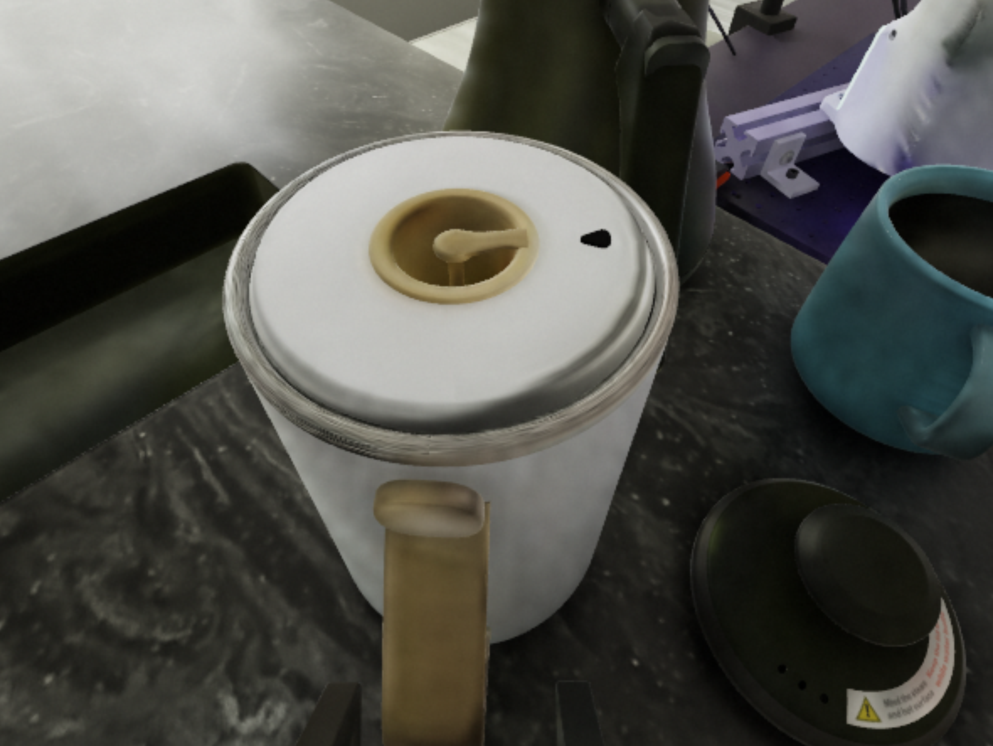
As the gripper's camera sees it, which way, up or down, to aim at the blue mug near column 953, row 261?
Answer: Up.
How much space is there between your fingertips and pixel column 276, row 69?
Answer: 449 millimetres.
Operator question: how far should I jog the arm left/right and up/down to center on pixel column 628, row 132?
Answer: Right 46 millimetres, then up 145 millimetres.
Which direction, left or right, aligns the end effector with the blue mug near column 953, row 261?
Answer: Right.
